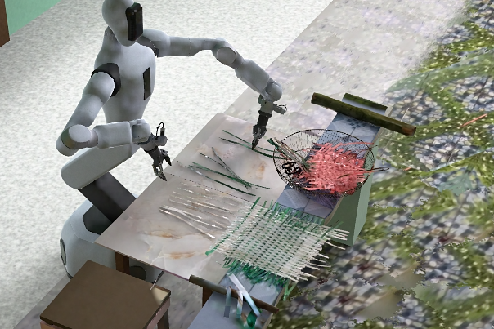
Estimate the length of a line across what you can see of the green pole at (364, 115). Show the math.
True size: about 55.5 cm
Edges: (311, 97), (414, 132)
Apparent size = sqrt((414 - 311)^2 + (132 - 97)^2) = 109 px
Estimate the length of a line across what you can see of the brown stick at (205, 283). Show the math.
True size: about 16.1 cm
Edges: (189, 278), (226, 291)
Apparent size = sqrt((226 - 189)^2 + (291 - 278)^2) = 39 px
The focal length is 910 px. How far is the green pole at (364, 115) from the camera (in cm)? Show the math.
Depth = focal length * true size / apparent size = 910 * 55.5 / 109 = 463.3 cm
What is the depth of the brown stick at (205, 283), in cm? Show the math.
Depth = focal length * true size / apparent size = 910 * 16.1 / 39 = 375.7 cm
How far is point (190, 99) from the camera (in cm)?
593.5
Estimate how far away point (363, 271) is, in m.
4.770
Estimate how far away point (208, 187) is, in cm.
426.3
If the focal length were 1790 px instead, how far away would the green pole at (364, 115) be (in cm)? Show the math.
Depth = focal length * true size / apparent size = 1790 * 55.5 / 109 = 911.4 cm
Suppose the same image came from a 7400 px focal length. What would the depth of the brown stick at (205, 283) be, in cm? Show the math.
Depth = focal length * true size / apparent size = 7400 * 16.1 / 39 = 3054.9 cm
